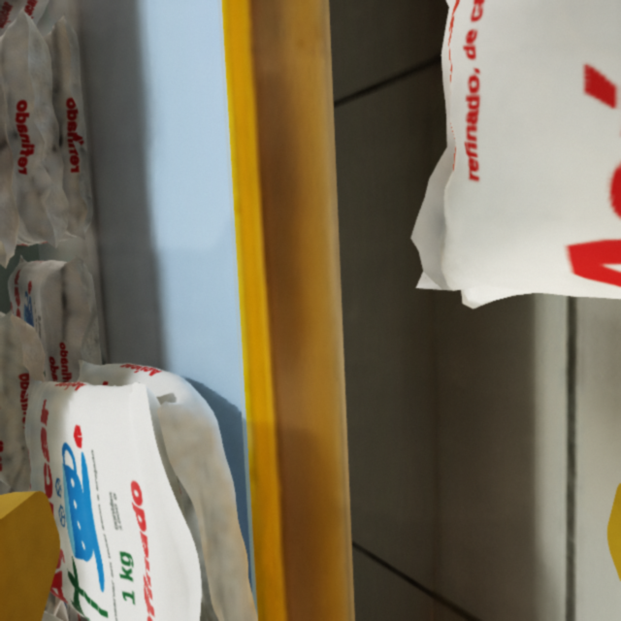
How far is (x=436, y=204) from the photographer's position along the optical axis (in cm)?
20.3

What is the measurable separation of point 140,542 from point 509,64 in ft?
0.753

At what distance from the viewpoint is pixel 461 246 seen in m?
0.179

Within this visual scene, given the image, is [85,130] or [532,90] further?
[85,130]

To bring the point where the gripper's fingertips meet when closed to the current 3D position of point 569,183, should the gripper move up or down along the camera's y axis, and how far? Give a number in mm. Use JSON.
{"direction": "up", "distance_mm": 65}

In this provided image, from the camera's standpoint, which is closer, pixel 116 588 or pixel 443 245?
pixel 443 245

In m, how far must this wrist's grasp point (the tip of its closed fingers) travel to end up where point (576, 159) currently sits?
0.104

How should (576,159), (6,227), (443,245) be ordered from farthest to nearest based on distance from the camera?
(6,227)
(443,245)
(576,159)

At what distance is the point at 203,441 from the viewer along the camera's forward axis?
22.4 cm

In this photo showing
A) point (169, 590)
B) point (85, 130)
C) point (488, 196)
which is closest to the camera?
point (488, 196)

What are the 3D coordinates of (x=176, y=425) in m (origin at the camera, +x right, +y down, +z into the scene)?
(-0.053, 0.045, 0.216)

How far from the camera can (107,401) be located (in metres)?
0.259

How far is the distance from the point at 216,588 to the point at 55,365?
285mm

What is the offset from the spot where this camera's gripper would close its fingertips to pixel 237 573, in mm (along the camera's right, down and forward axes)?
(-33, 74, 131)

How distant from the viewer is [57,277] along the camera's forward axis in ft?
1.411

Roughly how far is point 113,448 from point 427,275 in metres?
0.158

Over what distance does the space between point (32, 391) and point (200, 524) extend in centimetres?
24.0

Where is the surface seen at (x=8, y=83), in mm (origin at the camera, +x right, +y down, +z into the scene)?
(-216, -162, 396)

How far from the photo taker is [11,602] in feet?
0.264

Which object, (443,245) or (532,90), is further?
(443,245)

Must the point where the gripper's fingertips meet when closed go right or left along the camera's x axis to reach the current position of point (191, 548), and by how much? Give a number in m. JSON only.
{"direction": "left", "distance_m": 0.049}

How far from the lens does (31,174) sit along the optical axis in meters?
0.403

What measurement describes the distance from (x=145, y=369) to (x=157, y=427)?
0.299 ft

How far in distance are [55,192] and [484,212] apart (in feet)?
1.159

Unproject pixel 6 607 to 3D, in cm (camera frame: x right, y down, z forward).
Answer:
(-4.4, 4.3, 7.9)

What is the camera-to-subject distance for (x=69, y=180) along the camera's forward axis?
1.393ft

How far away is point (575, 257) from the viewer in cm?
14.8
